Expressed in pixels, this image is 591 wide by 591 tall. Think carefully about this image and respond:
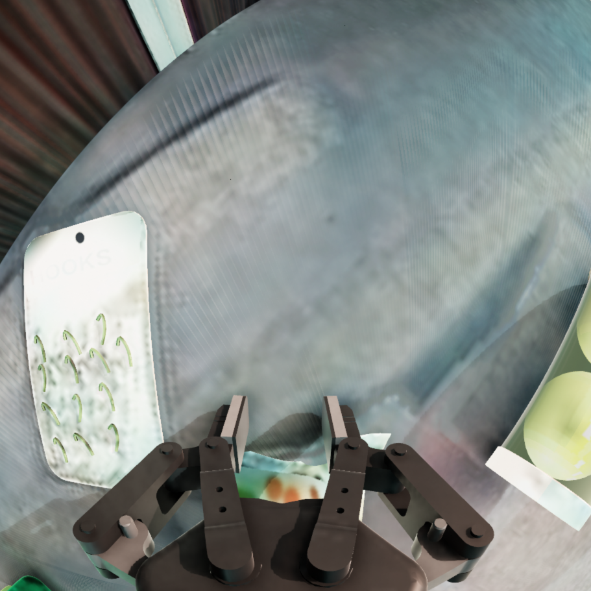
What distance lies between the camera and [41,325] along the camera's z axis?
17.5cm

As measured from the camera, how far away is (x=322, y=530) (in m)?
0.080

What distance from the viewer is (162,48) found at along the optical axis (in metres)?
0.376

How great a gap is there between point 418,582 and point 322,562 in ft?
0.095

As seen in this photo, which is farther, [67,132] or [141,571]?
[67,132]

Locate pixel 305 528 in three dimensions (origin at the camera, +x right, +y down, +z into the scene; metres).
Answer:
(0.003, 0.072, 0.089)

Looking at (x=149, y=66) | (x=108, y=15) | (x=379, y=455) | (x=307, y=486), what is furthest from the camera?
(x=149, y=66)

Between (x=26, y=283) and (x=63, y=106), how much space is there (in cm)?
35.9

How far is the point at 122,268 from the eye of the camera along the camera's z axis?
179 millimetres

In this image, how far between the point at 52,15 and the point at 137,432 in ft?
1.455

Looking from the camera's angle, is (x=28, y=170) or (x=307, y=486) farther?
(x=28, y=170)

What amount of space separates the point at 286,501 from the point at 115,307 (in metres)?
0.146

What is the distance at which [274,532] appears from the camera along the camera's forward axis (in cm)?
8.7

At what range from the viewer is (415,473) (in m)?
0.109

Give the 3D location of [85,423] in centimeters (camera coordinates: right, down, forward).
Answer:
(-12.8, 7.9, 17.2)

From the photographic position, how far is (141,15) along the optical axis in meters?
0.300

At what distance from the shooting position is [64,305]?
177 mm
